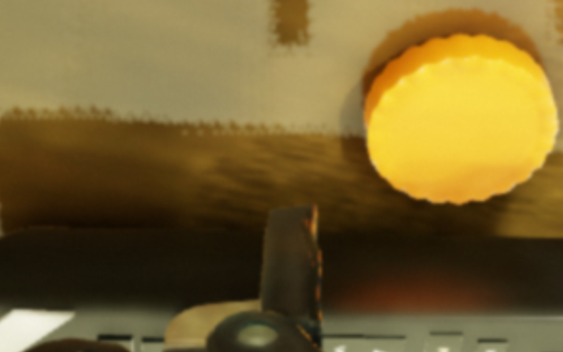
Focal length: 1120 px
How far away from the viewer does the orange disc at pixel (490, 120) sit? 7.3 in
Can you tell how far the point at (221, 262) is from the camera? 7.9 in
Estimate how far from the lens the point at (47, 267) is. 7.7 in
Work out how far the point at (240, 124) is from the camera's viewpoint. 7.7 in
Please report the distance between the lens and the point at (364, 0). 7.0 in
i need the depth for the point at (128, 31) 7.2 in
What is the distance between the camera and the point at (206, 18)? 7.1 in
From this vantage point, how far off is the point at (99, 294)? 7.5 in
